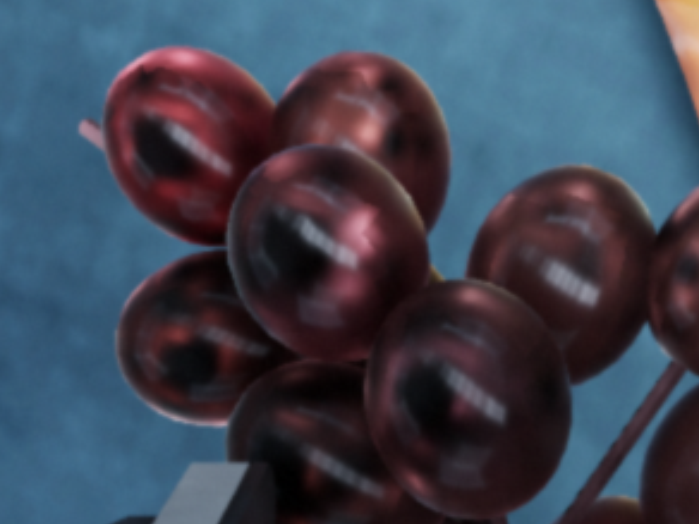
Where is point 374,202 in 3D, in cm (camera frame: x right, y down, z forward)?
(0.2, -0.5, 17.1)

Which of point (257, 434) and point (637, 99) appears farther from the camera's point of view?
point (637, 99)

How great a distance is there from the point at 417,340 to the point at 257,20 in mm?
172

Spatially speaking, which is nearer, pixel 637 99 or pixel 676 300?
pixel 676 300

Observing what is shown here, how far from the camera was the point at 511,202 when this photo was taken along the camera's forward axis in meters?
0.18

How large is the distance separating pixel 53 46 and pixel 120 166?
0.16 meters

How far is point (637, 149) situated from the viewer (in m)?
0.32

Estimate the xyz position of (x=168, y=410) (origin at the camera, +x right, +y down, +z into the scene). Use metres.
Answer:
(-0.017, 0.014, 0.190)

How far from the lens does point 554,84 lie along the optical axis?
0.32m

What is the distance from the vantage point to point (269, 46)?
331mm

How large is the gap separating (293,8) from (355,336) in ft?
0.54

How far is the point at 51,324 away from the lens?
1.146 ft

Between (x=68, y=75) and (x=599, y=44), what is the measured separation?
3.58 inches

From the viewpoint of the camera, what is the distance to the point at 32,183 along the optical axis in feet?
1.14

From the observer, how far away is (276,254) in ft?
0.56

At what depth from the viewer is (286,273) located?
0.558 ft

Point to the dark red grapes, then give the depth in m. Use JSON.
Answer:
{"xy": [314, 331], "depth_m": 0.173}
